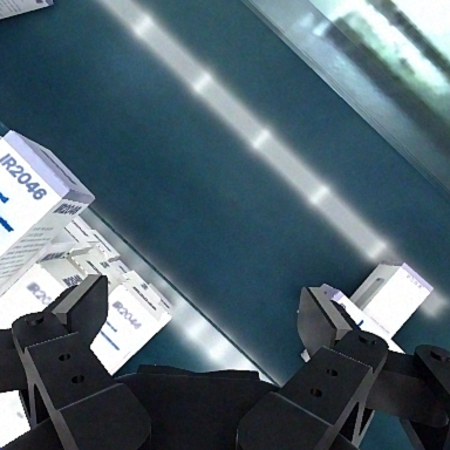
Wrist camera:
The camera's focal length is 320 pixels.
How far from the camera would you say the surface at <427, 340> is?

Approx. 43.9 cm.

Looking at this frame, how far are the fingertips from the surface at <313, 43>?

Approx. 41.5 cm.

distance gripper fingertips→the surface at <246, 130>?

Approx. 33.4 cm.

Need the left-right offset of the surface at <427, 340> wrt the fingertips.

Right 29.4 cm.

